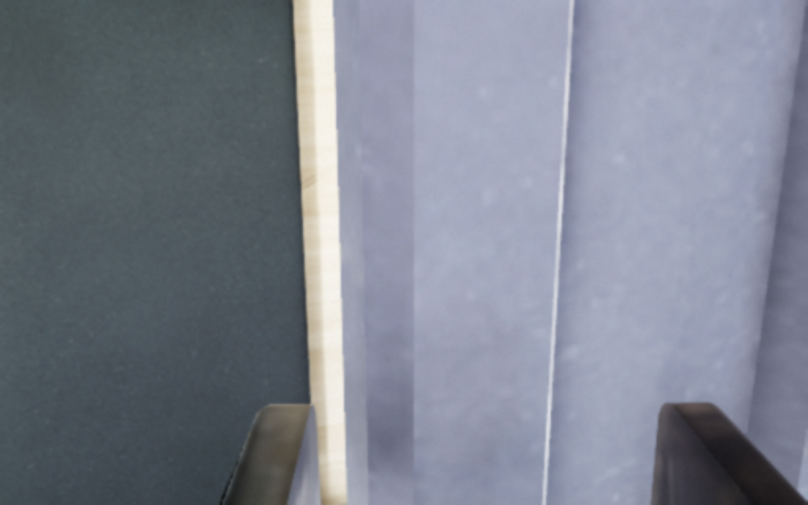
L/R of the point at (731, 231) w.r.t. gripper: Right.
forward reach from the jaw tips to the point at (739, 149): 22 mm.
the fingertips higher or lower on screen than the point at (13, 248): Lower.
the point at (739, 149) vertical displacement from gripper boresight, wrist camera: Up: 38 mm.
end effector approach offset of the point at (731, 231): 22 mm.
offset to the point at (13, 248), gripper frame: Left: 158 mm, down: 19 mm, forward: 180 mm.
